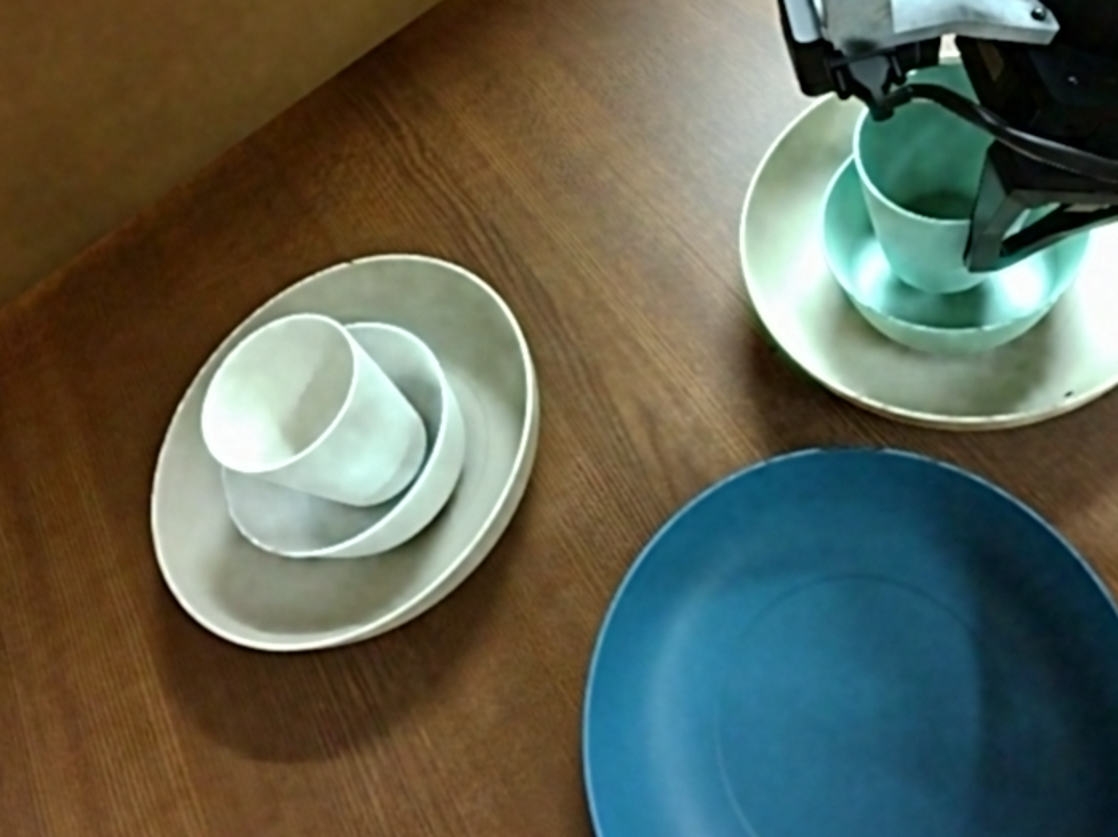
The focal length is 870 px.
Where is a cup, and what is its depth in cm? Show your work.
Position in the image: (367, 432)
Opposite edges: (216, 373), (425, 439)
Size in pixels = sqrt((425 - 216)^2 + (439 - 373)^2) = 219 px
Physical size: about 10.1 cm
Depth = focal length * physical size / size in pixels = 870 * 10.1 / 219 = 40.1 cm
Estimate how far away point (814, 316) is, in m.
0.436
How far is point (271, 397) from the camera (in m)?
0.426
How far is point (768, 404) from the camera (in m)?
0.429
